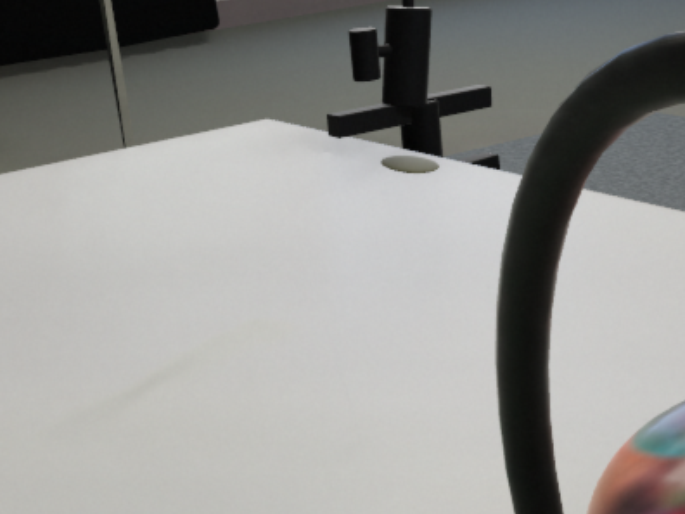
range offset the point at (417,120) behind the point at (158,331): 22 cm.
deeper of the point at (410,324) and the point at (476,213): The point at (476,213).
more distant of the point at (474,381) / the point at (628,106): The point at (474,381).
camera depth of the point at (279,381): 36 cm.
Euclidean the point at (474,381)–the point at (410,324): 5 cm.
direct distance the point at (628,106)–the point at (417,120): 55 cm.
